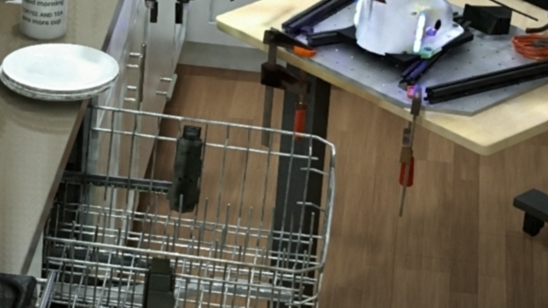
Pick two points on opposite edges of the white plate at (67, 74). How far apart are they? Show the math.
True size ≈ 20.0 cm
Edge pixels: (1, 68), (119, 68)
Apparent size = 119 − 1 = 118 px
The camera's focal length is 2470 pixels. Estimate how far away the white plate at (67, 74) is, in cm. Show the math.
Distance from the camera = focal length × true size / apparent size = 2470 × 20.0 / 118 = 418.6 cm
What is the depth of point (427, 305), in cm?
549.0
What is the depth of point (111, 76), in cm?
421.7
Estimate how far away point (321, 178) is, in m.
4.834
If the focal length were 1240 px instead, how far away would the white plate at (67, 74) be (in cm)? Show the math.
Distance from the camera = focal length × true size / apparent size = 1240 × 20.0 / 118 = 210.2 cm
